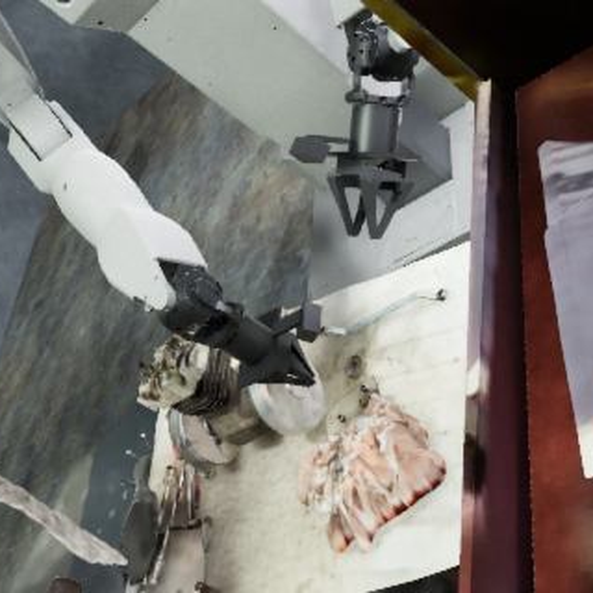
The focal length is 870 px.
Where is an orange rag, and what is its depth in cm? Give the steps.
Location: (356, 482)
Endpoints: (325, 513), (424, 424)
Size in pixels = sqrt((424 - 325)**2 + (513 - 424)**2) = 133 px
Real size ~ 17.9 cm
Distance from the camera = focal length * real size / size in pixels = 870 * 17.9 / 133 = 117.1 cm
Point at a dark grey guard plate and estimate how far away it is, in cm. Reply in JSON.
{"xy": [145, 501], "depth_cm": 144.7}
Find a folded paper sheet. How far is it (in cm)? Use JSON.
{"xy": [567, 178], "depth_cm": 70.5}
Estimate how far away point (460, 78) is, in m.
0.831
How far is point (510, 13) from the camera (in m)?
0.756
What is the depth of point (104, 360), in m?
2.677
